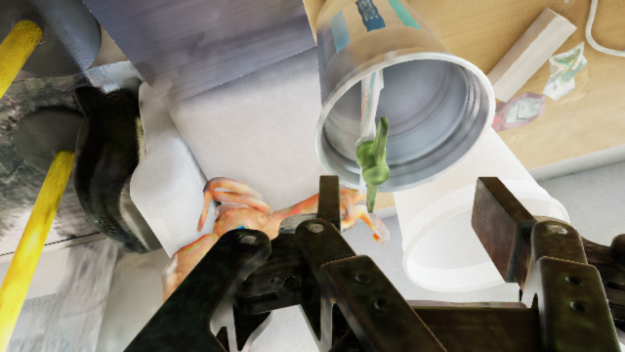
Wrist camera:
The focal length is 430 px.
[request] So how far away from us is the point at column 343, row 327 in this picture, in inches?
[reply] 4.0 inches
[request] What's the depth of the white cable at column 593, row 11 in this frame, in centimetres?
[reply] 33.2 centimetres
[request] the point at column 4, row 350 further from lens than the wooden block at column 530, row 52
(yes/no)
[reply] yes
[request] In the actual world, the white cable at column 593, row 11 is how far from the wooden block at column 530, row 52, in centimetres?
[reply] 5.4 centimetres
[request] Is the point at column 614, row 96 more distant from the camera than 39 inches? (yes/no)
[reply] no
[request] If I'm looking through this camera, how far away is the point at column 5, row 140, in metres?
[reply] 1.475 metres
